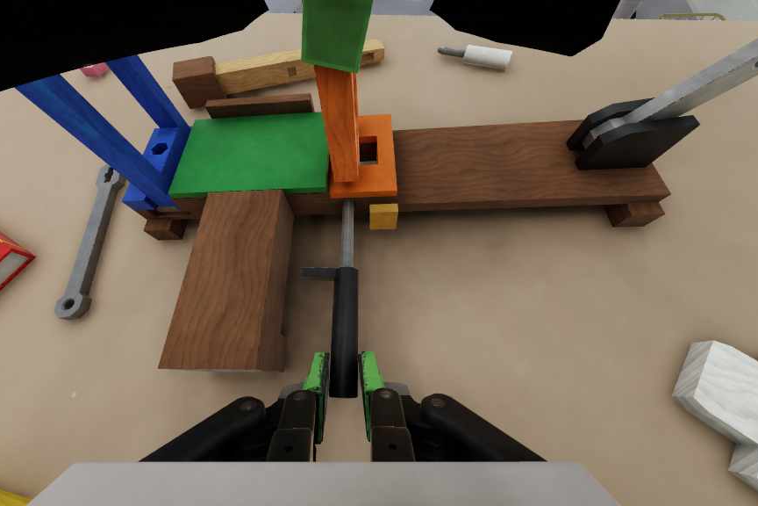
i need the depth for the lever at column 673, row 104
A) 6 in
B) 3 in
C) 12 in
D) 24 in
A) 6 in
Does reaching the lever mean moving the hand left or right?
A) left
B) right
B) right
